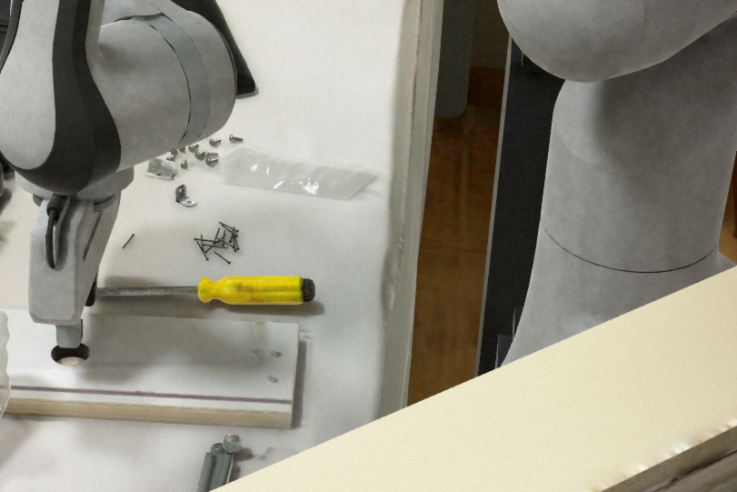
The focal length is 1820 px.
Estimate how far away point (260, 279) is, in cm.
145.0
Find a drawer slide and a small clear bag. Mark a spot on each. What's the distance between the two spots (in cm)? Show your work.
Drawer slide: at (212, 477), depth ≈ 127.4 cm
Small clear bag: at (293, 173), depth ≈ 161.1 cm
Gap in the image plane ≈ 23.8 cm
Depth gap = 161.1 - 127.4 = 33.7 cm
Distance = √(gap in the image plane² + depth gap²) = √(23.8² + 33.7²) = 41.3 cm
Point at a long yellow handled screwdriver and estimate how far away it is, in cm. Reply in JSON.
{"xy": [261, 292], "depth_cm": 144.7}
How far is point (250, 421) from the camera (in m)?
1.334
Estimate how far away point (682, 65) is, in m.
1.059
